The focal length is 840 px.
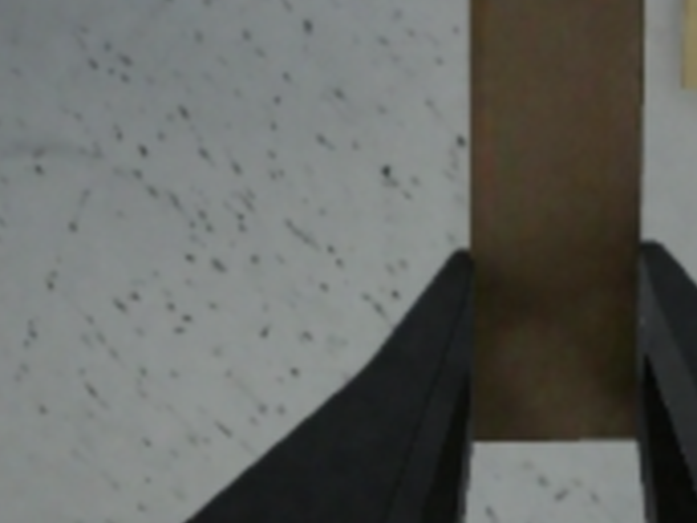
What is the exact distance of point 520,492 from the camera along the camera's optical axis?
283mm

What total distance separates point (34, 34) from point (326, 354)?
0.139 m

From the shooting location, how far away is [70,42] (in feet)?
0.937

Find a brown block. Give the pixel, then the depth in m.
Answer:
[557,346], 0.108 m

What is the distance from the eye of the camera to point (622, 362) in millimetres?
107

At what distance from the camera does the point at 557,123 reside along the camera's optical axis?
10.2cm

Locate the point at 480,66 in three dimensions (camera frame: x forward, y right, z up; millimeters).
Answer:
(102, 17, 24)

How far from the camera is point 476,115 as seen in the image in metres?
0.104

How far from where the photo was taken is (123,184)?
29.3cm

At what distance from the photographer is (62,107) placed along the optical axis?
29.2 cm

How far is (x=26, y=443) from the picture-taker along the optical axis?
1.063ft

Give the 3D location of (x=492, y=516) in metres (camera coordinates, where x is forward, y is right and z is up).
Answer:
(0.288, 0.051, -0.083)

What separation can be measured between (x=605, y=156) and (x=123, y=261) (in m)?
0.223
